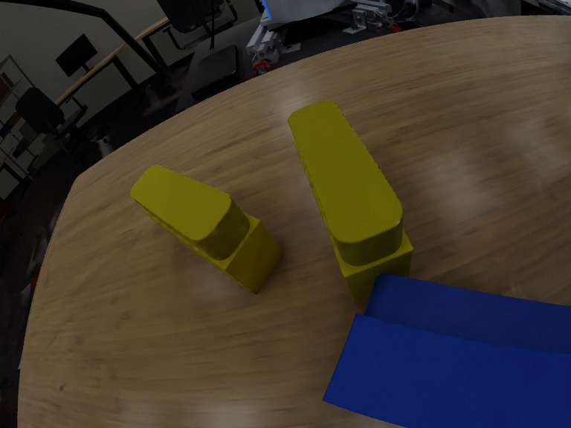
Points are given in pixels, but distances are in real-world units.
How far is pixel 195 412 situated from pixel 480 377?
0.15 m

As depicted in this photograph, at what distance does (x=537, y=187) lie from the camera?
0.13m

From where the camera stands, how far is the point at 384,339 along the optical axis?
0.311ft

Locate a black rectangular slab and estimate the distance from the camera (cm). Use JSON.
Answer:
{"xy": [218, 71], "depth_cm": 47.8}

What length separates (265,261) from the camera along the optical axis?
155 mm

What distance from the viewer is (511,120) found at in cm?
16.3

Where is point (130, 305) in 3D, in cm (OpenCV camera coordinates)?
(-12.2, 7.2, 18.9)

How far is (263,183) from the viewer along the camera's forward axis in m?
0.21

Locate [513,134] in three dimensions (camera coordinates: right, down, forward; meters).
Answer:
(0.172, -0.060, 0.156)

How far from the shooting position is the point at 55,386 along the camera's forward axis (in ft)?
0.54

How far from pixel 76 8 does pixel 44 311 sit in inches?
25.23

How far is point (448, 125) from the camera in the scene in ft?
0.60

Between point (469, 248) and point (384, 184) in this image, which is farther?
point (469, 248)

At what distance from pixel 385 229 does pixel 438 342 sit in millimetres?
49

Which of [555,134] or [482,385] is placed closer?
[482,385]

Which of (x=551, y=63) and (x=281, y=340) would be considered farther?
(x=551, y=63)

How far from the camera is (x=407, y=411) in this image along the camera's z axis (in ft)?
0.25

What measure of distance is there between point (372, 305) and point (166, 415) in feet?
0.46

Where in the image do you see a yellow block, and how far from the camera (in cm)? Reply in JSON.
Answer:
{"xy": [221, 239], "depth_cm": 12.6}
